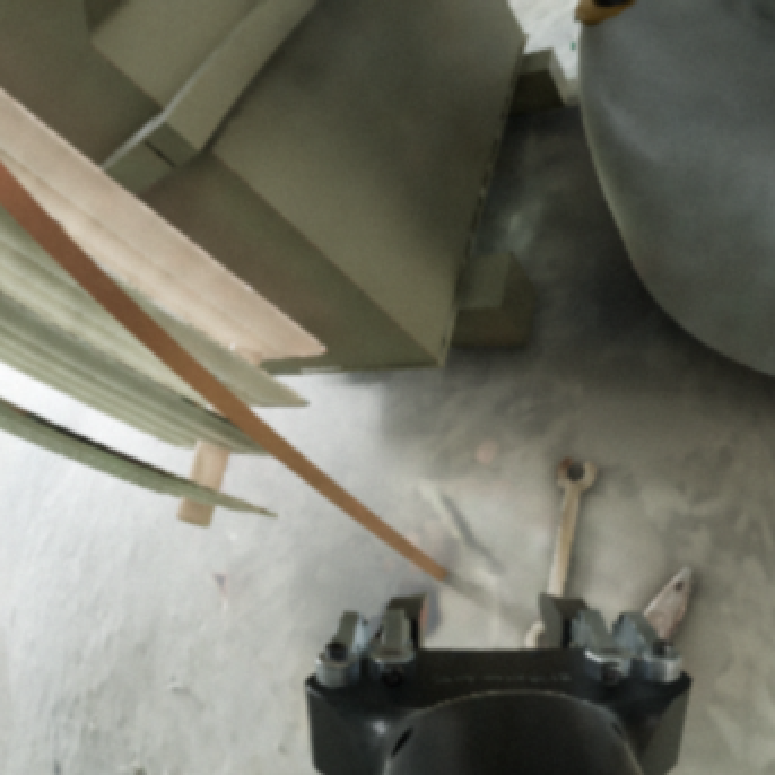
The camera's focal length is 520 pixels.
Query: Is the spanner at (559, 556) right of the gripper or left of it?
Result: Right, as far as I can tell.
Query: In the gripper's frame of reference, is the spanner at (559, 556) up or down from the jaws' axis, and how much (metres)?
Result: The up/down offset of the spanner at (559, 556) from the tool axis, in the gripper's frame, is 0.030 metres down.
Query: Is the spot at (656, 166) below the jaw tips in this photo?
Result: No.
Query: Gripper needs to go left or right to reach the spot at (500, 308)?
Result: Going by the photo, right.
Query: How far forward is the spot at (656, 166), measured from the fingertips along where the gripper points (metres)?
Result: Something like 0.044 metres.
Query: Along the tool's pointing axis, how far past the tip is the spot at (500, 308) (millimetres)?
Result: 261 millimetres in the pointing direction.
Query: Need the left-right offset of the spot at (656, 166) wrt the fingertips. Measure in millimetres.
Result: 109 millimetres to the right to line up with the spot at (656, 166).
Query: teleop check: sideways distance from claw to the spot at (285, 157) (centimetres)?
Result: For the spot at (285, 157): 13.0 centimetres to the left.
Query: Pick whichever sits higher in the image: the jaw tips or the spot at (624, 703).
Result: The jaw tips are higher in the image.
